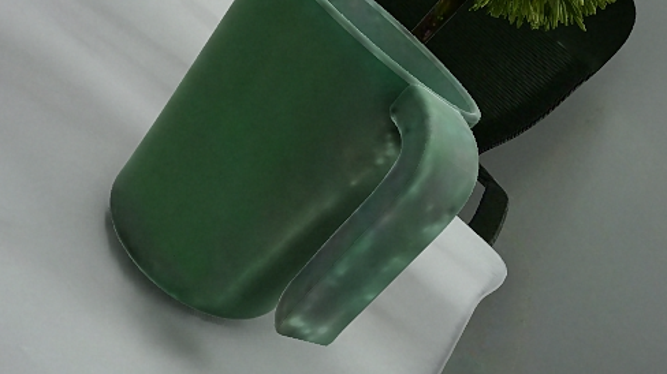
- Report the depth value at the green mug at 274,193.
- 20.9 cm
- the camera and the point at 96,272 more than 10 cm apart?
- yes
- From the camera, how far is the point at 12,137?
- 24.2 cm
- What's the camera depth reading for the point at 421,262?
- 42.4 cm
- So how far away from us is the point at 548,89 in this picture?
- 105.4 cm
